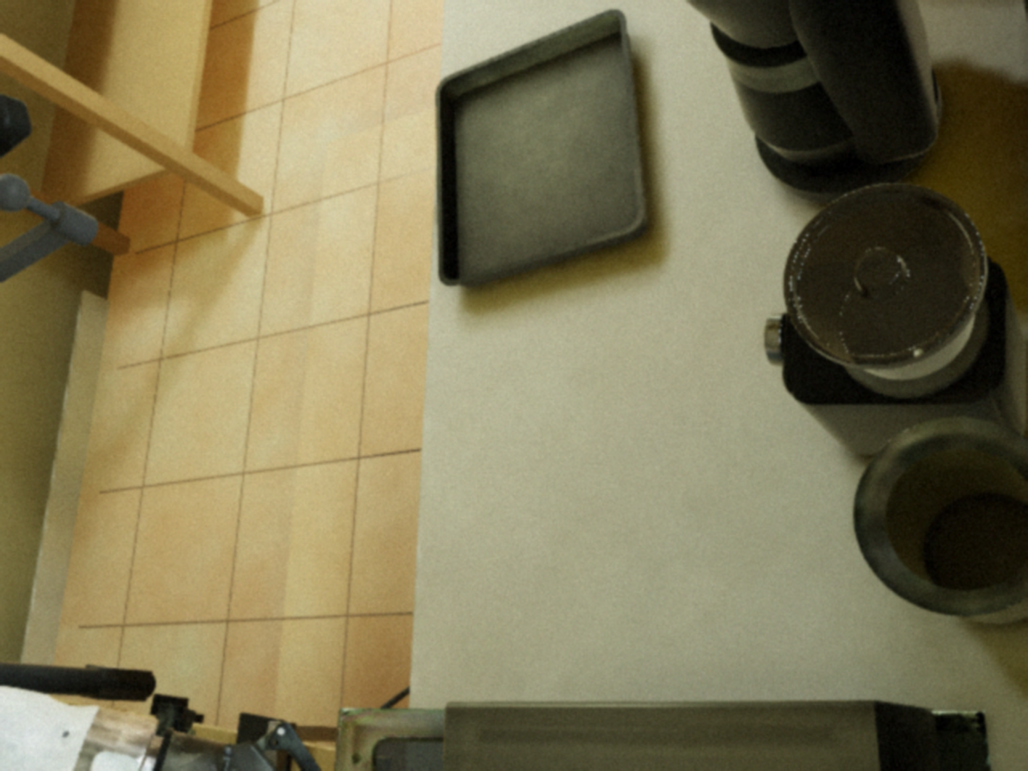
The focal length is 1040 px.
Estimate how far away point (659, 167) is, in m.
1.088
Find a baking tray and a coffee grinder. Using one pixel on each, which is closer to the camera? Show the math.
Baking tray: at (546, 171), depth ≈ 115.9 cm
Coffee grinder: at (932, 347), depth ≈ 62.5 cm
Comparison: 62.5 < 115.9
Closer to the camera: coffee grinder
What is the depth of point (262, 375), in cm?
263.3
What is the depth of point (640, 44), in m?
1.147
